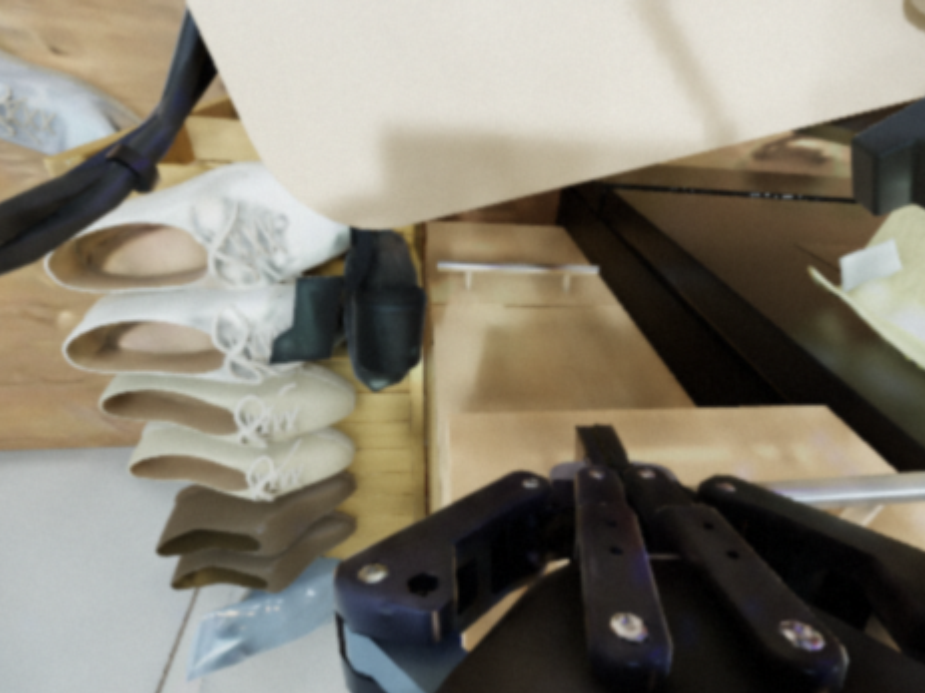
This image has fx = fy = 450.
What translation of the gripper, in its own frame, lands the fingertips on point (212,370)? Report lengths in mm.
293 mm left, 31 mm down and 225 mm forward
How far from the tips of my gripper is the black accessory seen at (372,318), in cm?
Roughly 25.1 cm
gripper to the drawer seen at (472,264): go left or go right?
Left
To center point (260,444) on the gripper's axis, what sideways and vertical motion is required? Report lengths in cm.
28.3 cm left and 11.8 cm down
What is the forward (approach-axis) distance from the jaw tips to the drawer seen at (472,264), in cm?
Roughly 40.5 cm
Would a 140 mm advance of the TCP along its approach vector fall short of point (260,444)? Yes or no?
Yes
